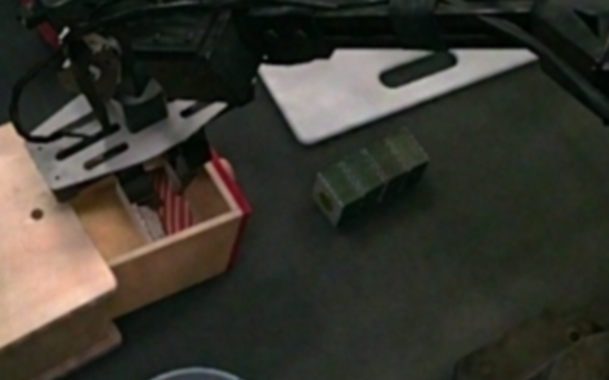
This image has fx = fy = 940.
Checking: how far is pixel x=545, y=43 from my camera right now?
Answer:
13.5 inches
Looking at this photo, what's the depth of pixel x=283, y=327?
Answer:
28.4 inches
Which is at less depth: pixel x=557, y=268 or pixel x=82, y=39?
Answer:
pixel x=82, y=39
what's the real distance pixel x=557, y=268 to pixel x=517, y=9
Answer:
18.4 inches
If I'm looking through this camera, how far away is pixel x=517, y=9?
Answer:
13.9 inches
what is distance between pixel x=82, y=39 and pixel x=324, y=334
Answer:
13.1 inches
